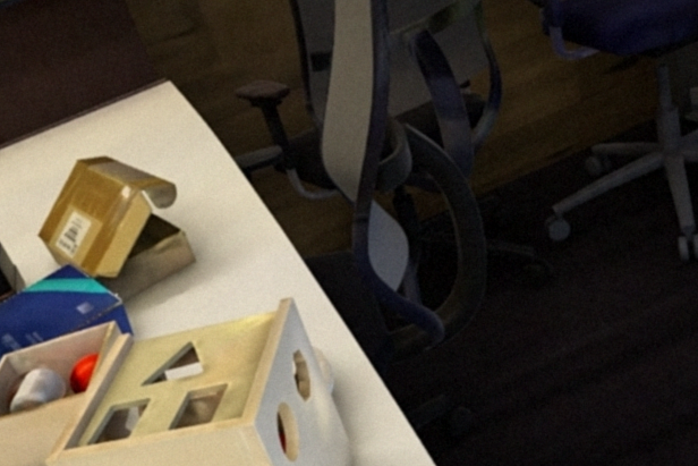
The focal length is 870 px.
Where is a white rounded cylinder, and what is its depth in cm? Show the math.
Pixel: (53, 384)
Edge pixels: (17, 393), (63, 379)
Apparent size = √((63 - 17)² + (393 - 379)²) = 48 px
Real size ≈ 4.3 cm
Depth = focal length · real size / apparent size = 870 · 4.3 / 48 = 77.9 cm
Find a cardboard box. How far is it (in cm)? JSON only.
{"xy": [84, 222], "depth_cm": 109.3}
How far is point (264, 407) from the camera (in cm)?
49.2
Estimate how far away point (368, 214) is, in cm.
113.8
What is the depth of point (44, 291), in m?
1.013
